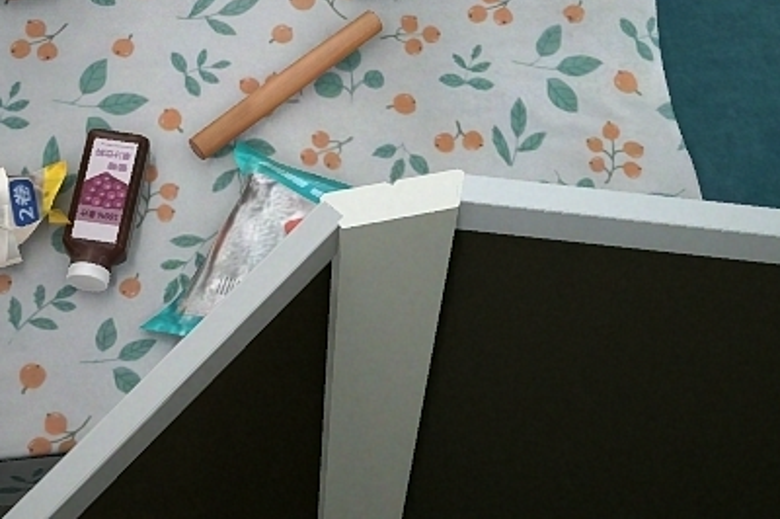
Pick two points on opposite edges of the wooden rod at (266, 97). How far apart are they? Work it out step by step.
Actual size ~ 24.5 cm
Edge pixels: (193, 151), (377, 17)
Size in the image = sqrt((377 - 193)**2 + (151 - 17)**2) = 228 px
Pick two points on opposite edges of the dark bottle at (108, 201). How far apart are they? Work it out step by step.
Actual size ~ 6.5 cm
Edge pixels: (72, 193), (138, 208)
Size in the image = sqrt((138 - 72)**2 + (208 - 193)**2) = 68 px
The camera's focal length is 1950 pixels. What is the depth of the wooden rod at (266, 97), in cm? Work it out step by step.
Distance from the camera = focal length * actual size / size in the image = 1950 * 24.5 / 228 = 209.5 cm
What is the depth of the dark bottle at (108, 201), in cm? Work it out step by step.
Distance from the camera = focal length * actual size / size in the image = 1950 * 6.5 / 68 = 186.4 cm
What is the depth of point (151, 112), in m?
2.001
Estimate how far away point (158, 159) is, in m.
1.978
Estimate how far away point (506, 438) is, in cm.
113.0
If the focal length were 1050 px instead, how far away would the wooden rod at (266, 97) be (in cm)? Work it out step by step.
Distance from the camera = focal length * actual size / size in the image = 1050 * 24.5 / 228 = 112.8 cm
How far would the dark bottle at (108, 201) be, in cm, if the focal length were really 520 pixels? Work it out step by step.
Distance from the camera = focal length * actual size / size in the image = 520 * 6.5 / 68 = 49.7 cm
